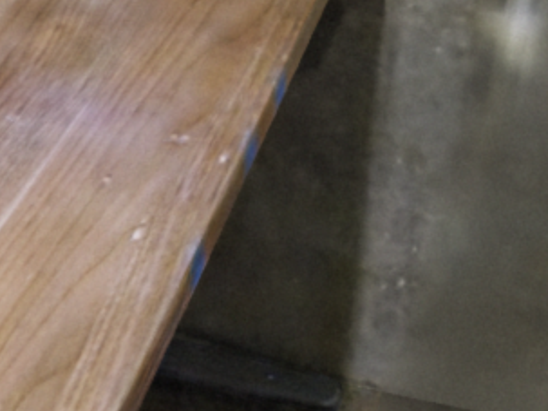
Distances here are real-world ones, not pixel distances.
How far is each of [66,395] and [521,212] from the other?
0.883 metres

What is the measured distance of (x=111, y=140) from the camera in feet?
1.923

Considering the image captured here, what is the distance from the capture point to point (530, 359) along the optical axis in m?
1.379

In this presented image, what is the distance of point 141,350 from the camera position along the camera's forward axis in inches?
18.15

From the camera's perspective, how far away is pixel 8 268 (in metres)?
0.504

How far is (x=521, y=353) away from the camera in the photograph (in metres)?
1.377

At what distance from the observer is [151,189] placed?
0.551 meters

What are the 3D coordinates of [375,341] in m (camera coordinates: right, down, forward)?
(0.151, 0.202, 1.444)

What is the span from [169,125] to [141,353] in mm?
181

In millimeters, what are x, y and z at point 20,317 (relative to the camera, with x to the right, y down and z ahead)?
(-125, 55, 478)

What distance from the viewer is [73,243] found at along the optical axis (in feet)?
1.700

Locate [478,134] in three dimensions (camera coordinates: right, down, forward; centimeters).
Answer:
(24.5, -8.4, 116.8)

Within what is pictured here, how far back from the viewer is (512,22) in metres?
1.066

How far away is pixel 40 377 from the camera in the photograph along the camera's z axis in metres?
0.450

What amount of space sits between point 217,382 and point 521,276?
1.646 feet

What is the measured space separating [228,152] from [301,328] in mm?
925
